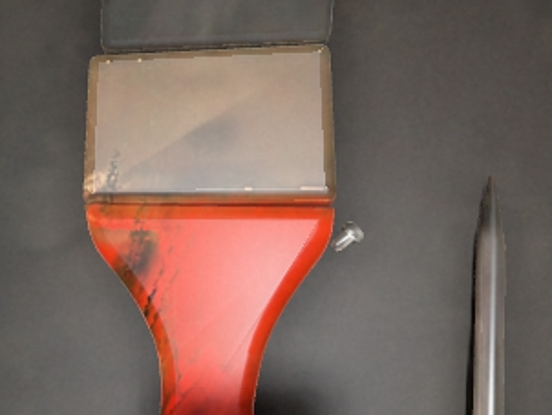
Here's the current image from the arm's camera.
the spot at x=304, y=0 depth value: 0.136m
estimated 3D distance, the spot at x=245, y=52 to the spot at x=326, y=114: 0.019m
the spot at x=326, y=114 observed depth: 0.126m
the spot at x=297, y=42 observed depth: 0.134m
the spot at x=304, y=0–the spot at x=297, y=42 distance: 0.009m
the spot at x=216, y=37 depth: 0.132m
